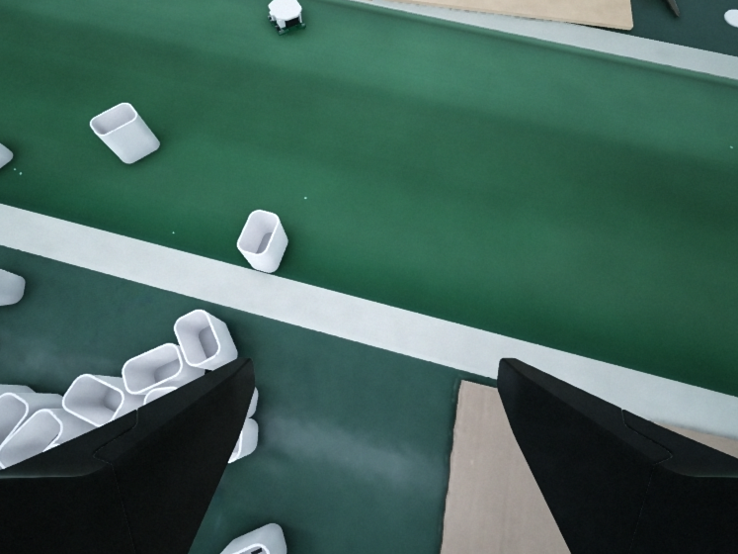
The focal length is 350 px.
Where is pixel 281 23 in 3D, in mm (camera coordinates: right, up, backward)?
(-109, 313, -433)

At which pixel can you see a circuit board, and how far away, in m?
[282,10], 0.432 m

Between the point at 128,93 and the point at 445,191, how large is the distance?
381mm

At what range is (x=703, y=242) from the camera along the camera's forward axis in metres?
0.358

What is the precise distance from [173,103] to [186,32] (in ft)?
0.380

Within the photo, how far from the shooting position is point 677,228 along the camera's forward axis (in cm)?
36.4

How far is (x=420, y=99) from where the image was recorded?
41.4 centimetres

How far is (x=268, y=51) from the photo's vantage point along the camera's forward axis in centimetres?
43.4

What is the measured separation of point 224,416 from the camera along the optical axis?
8.6cm

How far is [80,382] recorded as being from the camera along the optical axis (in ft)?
0.857

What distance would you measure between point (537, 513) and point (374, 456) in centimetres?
13.1

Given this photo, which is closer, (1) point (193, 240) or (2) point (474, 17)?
(1) point (193, 240)

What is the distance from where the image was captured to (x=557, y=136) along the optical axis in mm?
400

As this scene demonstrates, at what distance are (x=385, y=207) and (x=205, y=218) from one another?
0.605ft

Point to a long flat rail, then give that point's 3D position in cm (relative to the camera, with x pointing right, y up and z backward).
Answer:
(267, 289), at (-9.6, -1.2, -32.8)

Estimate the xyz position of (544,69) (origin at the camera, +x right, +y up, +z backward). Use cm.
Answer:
(21.8, 25.7, -43.5)

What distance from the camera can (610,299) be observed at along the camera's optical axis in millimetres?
335

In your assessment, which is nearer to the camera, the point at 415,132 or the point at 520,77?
the point at 415,132

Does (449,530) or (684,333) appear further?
(684,333)
